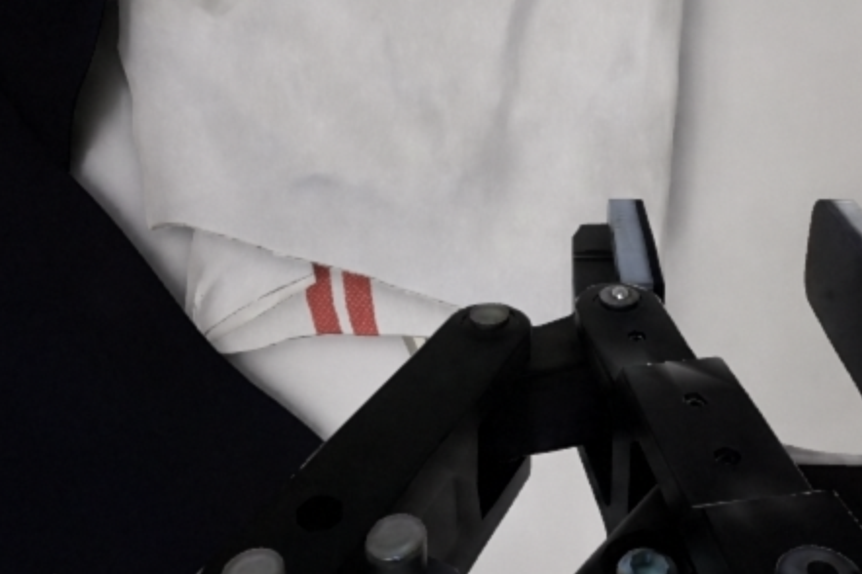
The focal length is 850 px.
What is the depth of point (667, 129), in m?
0.25
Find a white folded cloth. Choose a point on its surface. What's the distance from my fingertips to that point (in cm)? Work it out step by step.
Where the fingertips would meet: pixel (723, 243), depth ≈ 16.6 cm
White folded cloth: pixel (508, 2), depth ≈ 25.0 cm
Forward = object depth - fingertip depth = 25.0 - 16.6 = 8.4 cm
Right of the fingertips ≈ -4.3 cm
Down from the fingertips ≈ -6.5 cm
Straight-line distance = sqrt(forward^2 + right^2 + down^2) = sqrt(8.4^2 + (-4.3)^2 + (-6.5)^2) = 11.5 cm
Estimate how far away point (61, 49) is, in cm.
27.7
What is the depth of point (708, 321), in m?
0.28
